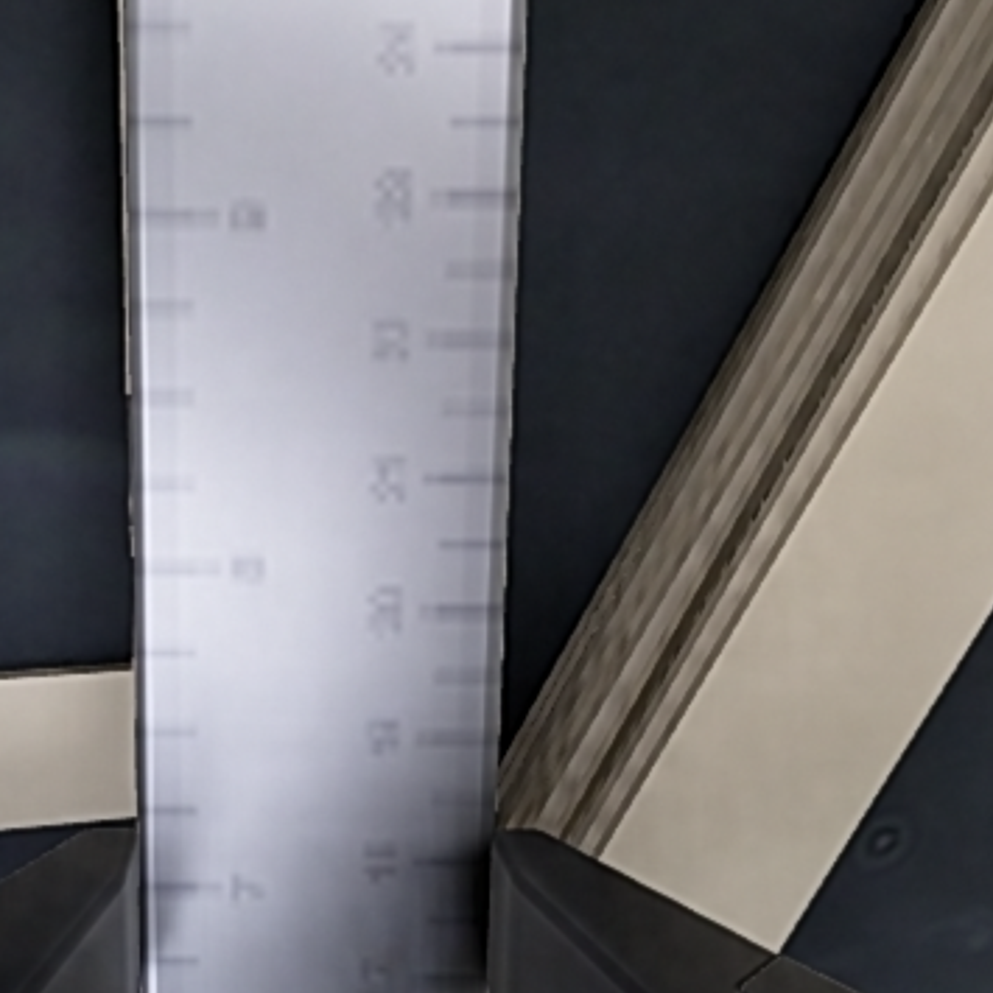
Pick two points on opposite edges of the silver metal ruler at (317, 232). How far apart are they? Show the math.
Actual span ~ 2.6 cm
Edge pixels: (126, 232), (517, 232)
Span in pixels = 517 - 126 = 391 px
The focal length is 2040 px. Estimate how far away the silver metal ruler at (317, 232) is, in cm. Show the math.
Distance from the camera = focal length * actual span / span in pixels = 2040 * 2.6 / 391 = 13.6 cm
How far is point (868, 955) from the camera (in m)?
0.234
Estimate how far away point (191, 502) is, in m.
0.140
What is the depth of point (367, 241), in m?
0.135
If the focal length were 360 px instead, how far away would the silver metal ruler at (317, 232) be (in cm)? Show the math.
Distance from the camera = focal length * actual span / span in pixels = 360 * 2.6 / 391 = 2.4 cm
